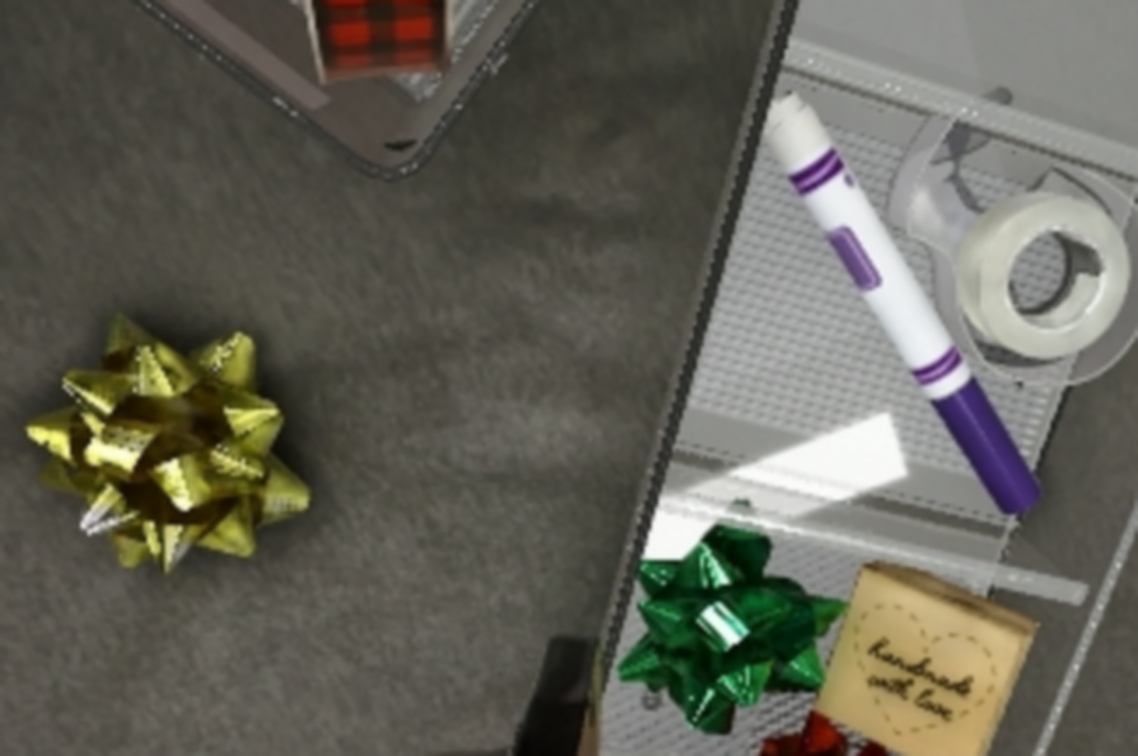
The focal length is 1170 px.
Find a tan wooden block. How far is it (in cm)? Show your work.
Location: (905, 631)
Endpoints: (837, 636), (1004, 703)
Size in pixels = √((1004 − 837)² + (703 − 636)²) = 180 px
True size ≈ 5.2 cm
Distance = focal length × true size / size in pixels = 1170 × 5.2 / 180 = 33.8 cm
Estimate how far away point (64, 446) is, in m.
0.299
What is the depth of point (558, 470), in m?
0.336
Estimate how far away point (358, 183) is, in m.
0.306
